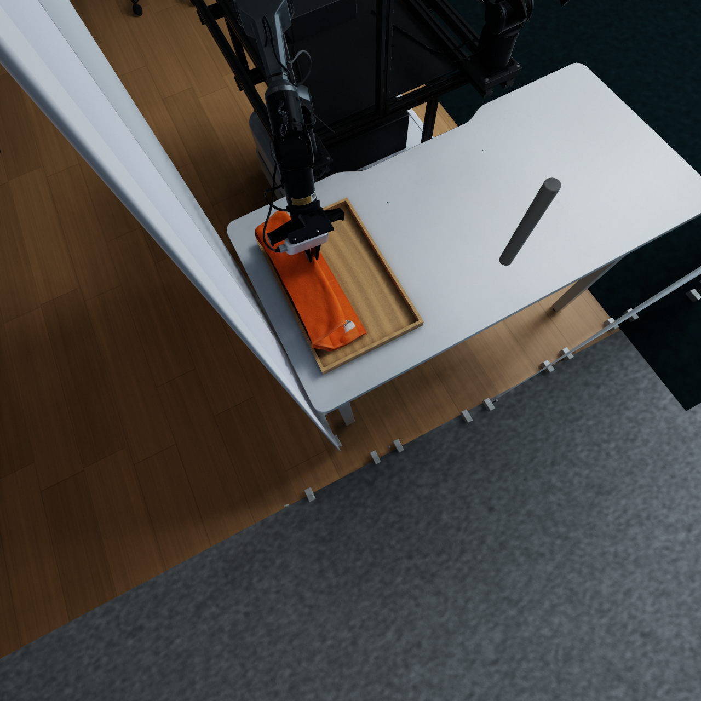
Do you think the wooden tray wall seen at (327, 369) or the spot at (561, 107) is closer to the camera? Use a full sentence.
Answer:
Looking at the wooden tray wall seen at (327, 369) and the spot at (561, 107), the camera sits closer to the wooden tray wall seen at (327, 369).
What's the distance from my viewpoint to the spot at (321, 172)? Use a full sentence.
Answer:
The camera is separated from the spot at (321, 172) by 1.08 m.
Estimate how far from the lens the spot at (464, 121) is. Use a full sentence.
Answer:
By my estimate, the spot at (464, 121) is 2.08 m from the camera.
Report the depth value at the spot at (217, 379). Tell me briefly.
Answer:
The spot at (217, 379) is at a depth of 1.71 m.
Give me the range from the camera to the spot at (682, 375). Use a full sentence.
Answer:
The spot at (682, 375) lies at roughly 1.61 m from the camera.
